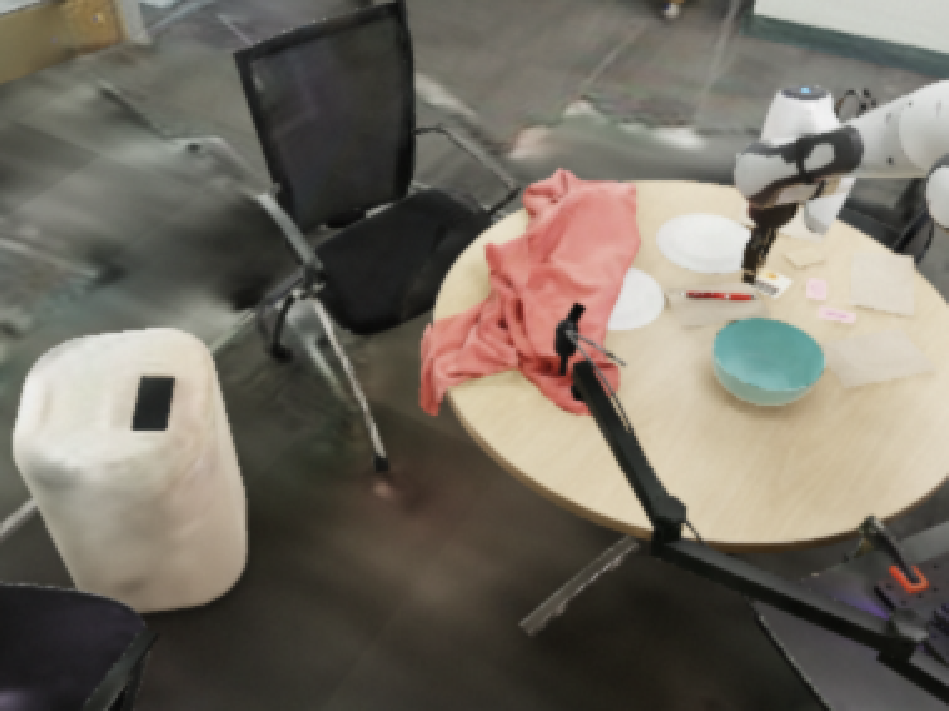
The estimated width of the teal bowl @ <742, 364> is 19 centimeters.
